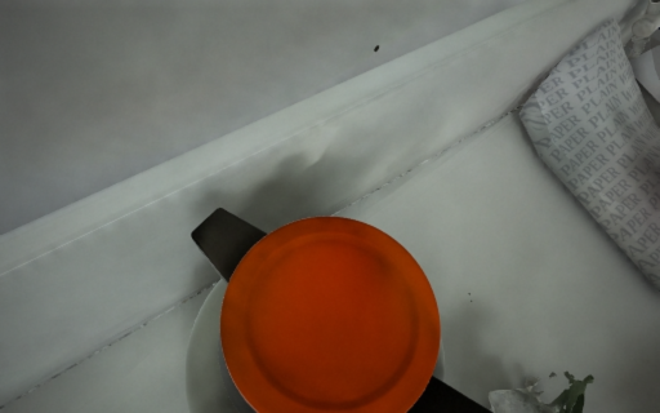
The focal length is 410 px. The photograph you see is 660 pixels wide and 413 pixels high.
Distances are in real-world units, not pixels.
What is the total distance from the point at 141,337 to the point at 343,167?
0.685 ft

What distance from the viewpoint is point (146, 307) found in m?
0.308

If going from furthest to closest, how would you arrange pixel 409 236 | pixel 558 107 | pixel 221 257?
pixel 558 107 → pixel 409 236 → pixel 221 257

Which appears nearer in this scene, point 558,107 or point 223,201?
point 223,201

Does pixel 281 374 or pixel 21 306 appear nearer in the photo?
pixel 281 374

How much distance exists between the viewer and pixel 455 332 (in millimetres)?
350

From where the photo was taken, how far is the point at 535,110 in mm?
443

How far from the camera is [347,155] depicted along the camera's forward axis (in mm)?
312

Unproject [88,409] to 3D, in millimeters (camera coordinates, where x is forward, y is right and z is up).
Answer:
(297, -175, -147)

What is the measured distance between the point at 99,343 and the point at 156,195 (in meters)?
0.163

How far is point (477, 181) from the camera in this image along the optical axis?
0.429 m

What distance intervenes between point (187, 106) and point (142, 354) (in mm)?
212

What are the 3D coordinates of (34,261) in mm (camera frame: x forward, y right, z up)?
(197, -142, -26)

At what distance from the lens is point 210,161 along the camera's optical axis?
232 millimetres

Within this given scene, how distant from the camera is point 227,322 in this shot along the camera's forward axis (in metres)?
0.162

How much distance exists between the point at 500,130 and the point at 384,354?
0.379m

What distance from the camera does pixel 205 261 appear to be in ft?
1.008
